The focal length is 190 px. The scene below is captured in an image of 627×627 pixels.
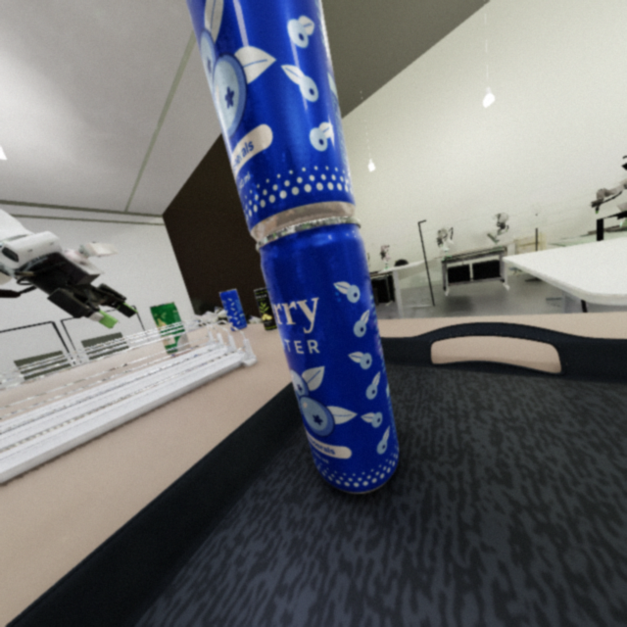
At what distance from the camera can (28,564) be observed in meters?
0.105

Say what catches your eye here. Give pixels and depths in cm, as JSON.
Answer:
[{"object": "blue water can", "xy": [270, 112], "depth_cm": 6.4}]

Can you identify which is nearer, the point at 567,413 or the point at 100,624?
the point at 100,624

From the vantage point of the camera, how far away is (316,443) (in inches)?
3.84

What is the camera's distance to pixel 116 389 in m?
0.312

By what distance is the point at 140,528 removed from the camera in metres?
0.088

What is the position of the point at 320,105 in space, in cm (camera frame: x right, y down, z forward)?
(0.3, -7.3, 6.7)

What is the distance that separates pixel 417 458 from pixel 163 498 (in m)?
0.136

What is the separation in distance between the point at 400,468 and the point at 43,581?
0.189 m

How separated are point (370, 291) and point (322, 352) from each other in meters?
0.036

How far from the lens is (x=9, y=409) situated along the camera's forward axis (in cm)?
36.9

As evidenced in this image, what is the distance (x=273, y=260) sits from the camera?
0.256 ft

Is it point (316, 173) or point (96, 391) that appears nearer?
point (316, 173)

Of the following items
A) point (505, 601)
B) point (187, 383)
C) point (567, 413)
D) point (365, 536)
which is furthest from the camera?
point (187, 383)

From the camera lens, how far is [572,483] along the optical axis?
0.277 ft

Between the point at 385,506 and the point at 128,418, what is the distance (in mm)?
285

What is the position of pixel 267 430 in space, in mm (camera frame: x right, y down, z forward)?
(-33, 86, 141)

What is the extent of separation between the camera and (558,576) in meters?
0.063
